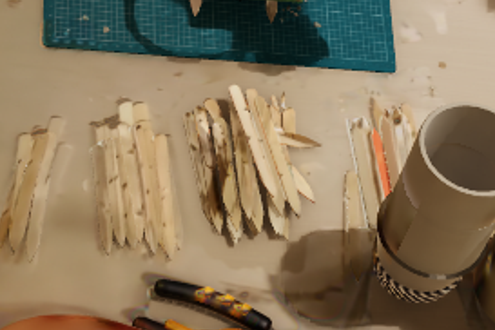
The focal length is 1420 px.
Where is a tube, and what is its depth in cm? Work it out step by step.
Position in the image: (445, 211)
Endpoints: (398, 179), (494, 228)
Span in the image = √((494 − 398)² + (228 − 179)²) = 108 px
True span ≈ 7.8 cm
Distance = focal length × true span ÷ span in the image = 1420 × 7.8 ÷ 108 = 102.6 cm
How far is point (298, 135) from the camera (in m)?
1.172
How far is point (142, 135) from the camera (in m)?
1.134
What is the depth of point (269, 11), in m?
1.222
